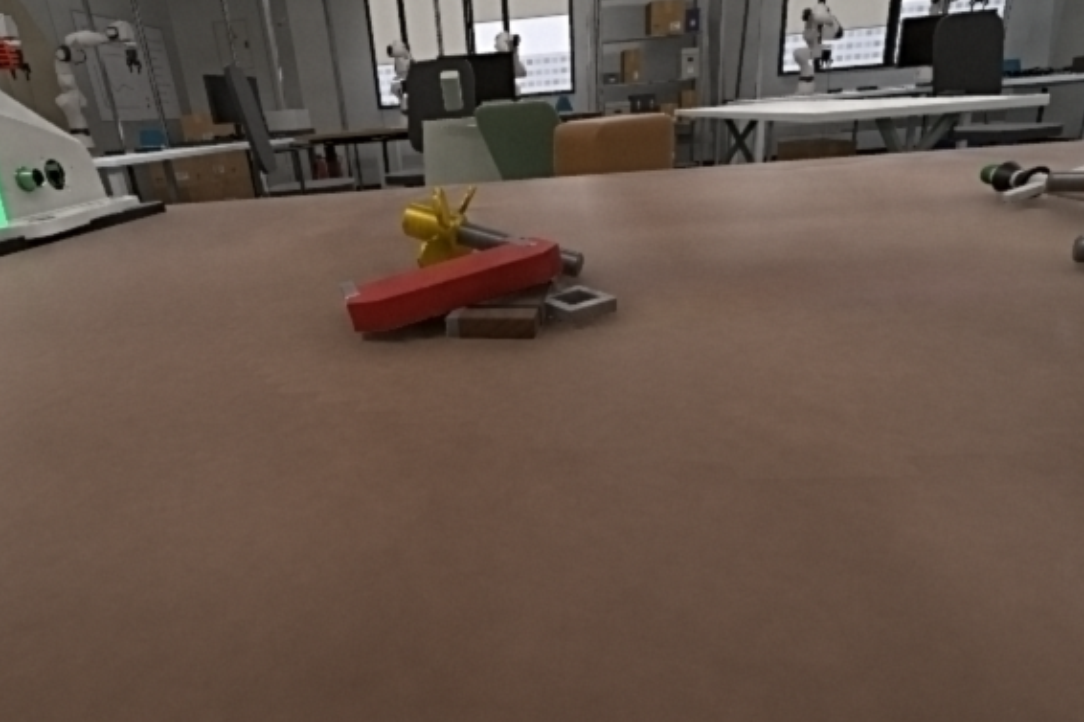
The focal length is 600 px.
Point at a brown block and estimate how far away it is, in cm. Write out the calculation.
Location: (521, 307)
Edges: (450, 338), (595, 290)
Size in pixels = √((595 − 450)² + (338 − 290)²) = 153 px
Physical size ≈ 5.0 cm
Depth = focal length × physical size / size in pixels = 600 × 5.0 / 153 = 19.6 cm
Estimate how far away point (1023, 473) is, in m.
0.100
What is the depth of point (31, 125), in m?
0.444
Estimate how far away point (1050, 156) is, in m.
0.446
